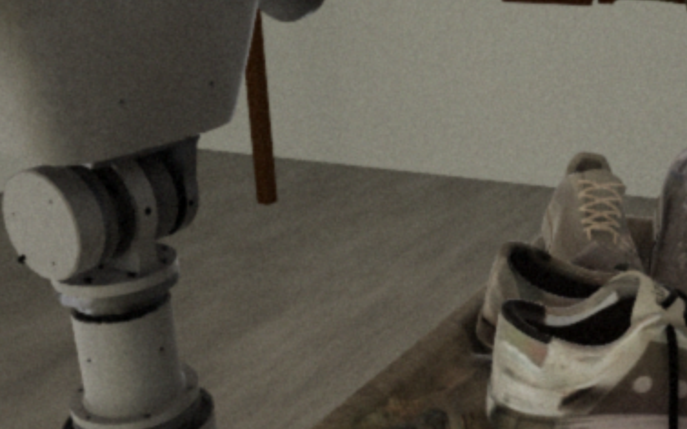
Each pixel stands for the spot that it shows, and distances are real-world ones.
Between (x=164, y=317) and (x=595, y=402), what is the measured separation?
446 millimetres

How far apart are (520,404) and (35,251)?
0.467 metres

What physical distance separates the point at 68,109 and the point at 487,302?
402mm

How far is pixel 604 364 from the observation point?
0.529 metres

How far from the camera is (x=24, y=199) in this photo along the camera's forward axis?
705mm

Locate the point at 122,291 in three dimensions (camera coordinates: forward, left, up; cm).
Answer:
(73.4, 21.2, -7.4)

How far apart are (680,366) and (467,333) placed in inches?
9.01

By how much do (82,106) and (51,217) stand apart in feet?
0.453

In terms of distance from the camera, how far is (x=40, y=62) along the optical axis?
0.565 metres

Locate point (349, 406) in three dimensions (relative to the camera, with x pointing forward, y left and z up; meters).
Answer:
(0.595, -0.006, -0.153)

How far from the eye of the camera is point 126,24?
60.5 cm

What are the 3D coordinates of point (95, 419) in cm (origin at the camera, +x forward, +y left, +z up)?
(78.2, 25.3, -20.9)

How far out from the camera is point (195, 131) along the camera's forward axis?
718 mm

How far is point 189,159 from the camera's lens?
77.7 centimetres

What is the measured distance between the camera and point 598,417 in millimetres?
542

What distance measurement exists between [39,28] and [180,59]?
13.9 centimetres

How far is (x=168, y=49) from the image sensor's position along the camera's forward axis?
2.140 feet

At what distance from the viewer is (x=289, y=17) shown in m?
0.857
